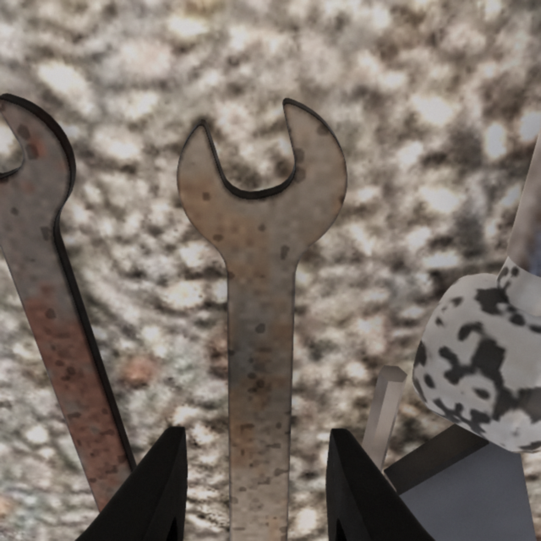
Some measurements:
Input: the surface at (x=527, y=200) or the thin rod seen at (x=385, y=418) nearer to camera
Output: the surface at (x=527, y=200)
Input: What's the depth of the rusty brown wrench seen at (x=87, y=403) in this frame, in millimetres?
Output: about 117 mm
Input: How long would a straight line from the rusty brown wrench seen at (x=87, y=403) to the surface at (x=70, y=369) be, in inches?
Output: about 0.3 in
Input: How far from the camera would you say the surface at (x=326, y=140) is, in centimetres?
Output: about 9.2 cm
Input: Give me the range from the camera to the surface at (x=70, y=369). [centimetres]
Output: about 11.3 cm
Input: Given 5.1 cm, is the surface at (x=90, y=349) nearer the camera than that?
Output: no
